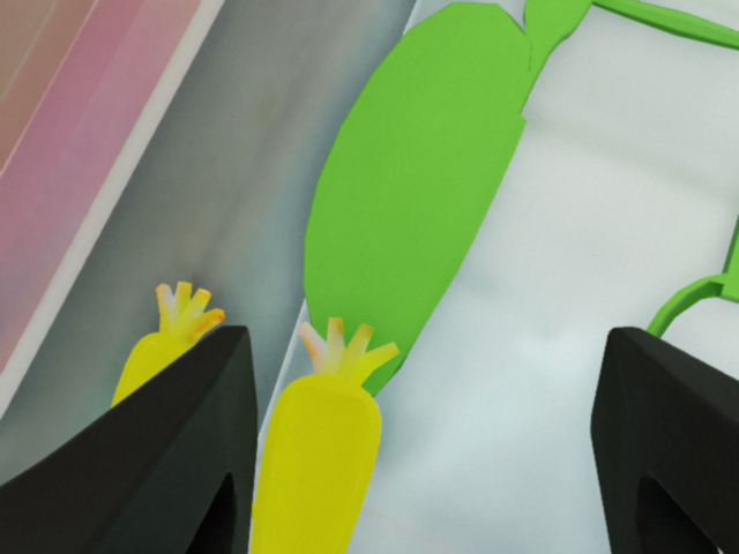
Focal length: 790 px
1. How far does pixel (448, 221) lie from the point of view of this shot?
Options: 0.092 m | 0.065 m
0.092 m
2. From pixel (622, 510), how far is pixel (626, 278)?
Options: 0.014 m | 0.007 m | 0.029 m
0.029 m
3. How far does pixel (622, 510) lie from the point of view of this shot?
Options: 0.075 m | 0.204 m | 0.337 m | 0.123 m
0.075 m
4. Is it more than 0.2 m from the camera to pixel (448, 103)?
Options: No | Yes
No
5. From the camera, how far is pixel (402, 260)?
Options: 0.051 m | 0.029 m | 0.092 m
0.092 m
